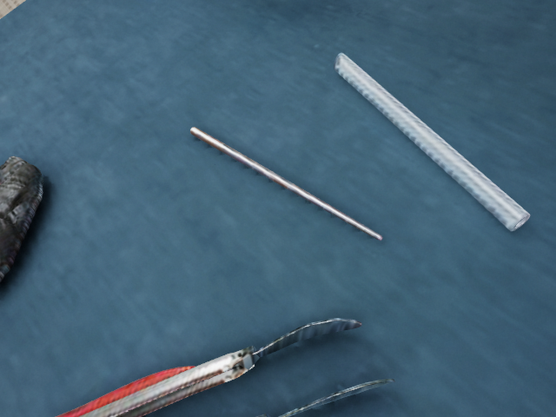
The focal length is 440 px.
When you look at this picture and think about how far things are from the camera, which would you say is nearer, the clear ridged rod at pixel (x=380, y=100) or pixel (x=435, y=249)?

Pixel (x=435, y=249)

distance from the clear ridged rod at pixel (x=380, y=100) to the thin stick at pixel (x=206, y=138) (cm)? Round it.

About 14 centimetres

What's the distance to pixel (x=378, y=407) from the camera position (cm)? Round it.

About 24 centimetres

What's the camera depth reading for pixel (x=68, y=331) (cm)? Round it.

About 30 centimetres

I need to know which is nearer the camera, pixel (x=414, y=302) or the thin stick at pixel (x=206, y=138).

Pixel (x=414, y=302)

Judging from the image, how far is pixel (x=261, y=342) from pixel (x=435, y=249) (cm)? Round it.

About 12 centimetres

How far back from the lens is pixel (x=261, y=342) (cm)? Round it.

About 27 centimetres

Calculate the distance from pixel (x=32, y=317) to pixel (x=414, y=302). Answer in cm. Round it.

About 26 centimetres

